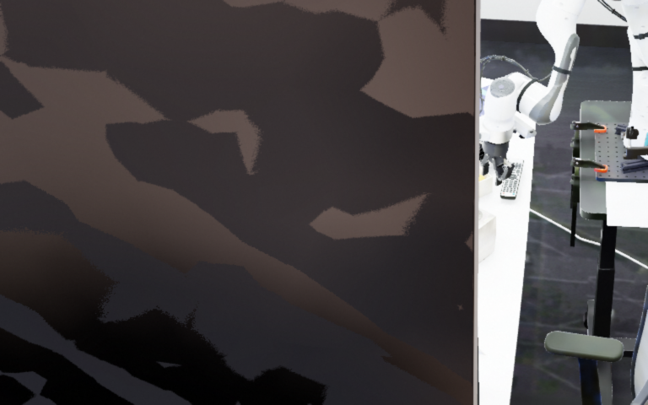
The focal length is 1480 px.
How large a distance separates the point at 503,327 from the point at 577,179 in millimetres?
594

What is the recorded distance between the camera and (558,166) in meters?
5.993

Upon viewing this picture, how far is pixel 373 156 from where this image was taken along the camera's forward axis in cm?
242.0

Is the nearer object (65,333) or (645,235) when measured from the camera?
(65,333)

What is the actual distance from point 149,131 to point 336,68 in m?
0.369

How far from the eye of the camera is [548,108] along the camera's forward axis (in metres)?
4.029

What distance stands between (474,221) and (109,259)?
0.698m

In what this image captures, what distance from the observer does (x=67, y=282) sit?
283.4 centimetres

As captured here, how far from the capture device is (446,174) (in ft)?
7.884

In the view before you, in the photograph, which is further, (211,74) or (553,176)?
(553,176)

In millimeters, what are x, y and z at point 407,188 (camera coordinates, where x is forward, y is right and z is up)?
(2440, 139, 23)

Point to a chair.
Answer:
(595, 348)

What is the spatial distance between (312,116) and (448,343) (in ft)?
1.659

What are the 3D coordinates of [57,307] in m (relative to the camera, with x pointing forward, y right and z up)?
(2.882, -0.519, -0.205)

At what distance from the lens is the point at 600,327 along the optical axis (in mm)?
4858

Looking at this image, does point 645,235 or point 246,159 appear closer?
point 246,159

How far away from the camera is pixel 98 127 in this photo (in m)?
2.591

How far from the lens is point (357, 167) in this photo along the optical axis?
2.441 metres
